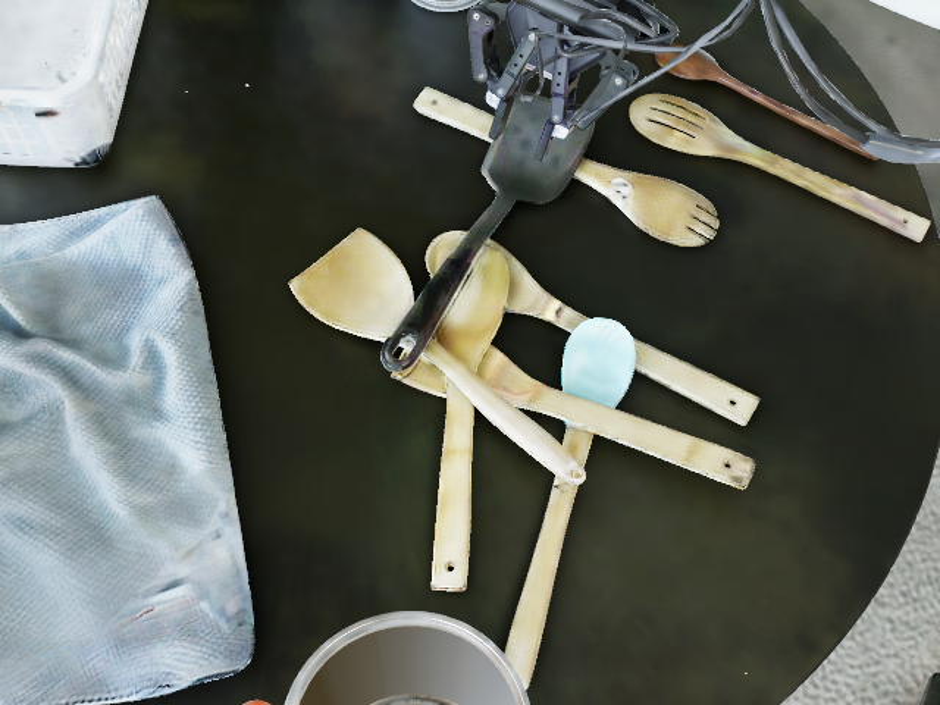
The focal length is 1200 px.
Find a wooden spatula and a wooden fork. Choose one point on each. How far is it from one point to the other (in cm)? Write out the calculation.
Wooden spatula: pixel (363, 297), depth ≈ 100.8 cm
Wooden fork: pixel (669, 201), depth ≈ 106.5 cm
Gap across the image ≈ 27.9 cm
Depth gap = 106.5 - 100.8 = 5.7 cm
Distance = √(gap across the image² + depth gap²) = √(27.9² + 5.7²) = 28.5 cm
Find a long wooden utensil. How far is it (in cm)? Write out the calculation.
Position in the image: (561, 406)
Edge pixels: (479, 365), (748, 483)
Size in the image = √((748 - 479)² + (483 - 365)²) = 294 px
Real size ≈ 23.2 cm
Distance = focal length · real size / size in the image = 1200 · 23.2 / 294 = 94.7 cm
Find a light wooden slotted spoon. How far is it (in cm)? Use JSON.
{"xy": [914, 226], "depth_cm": 106.0}
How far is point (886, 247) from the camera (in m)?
1.058
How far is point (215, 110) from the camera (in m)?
1.120
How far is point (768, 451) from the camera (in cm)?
95.5
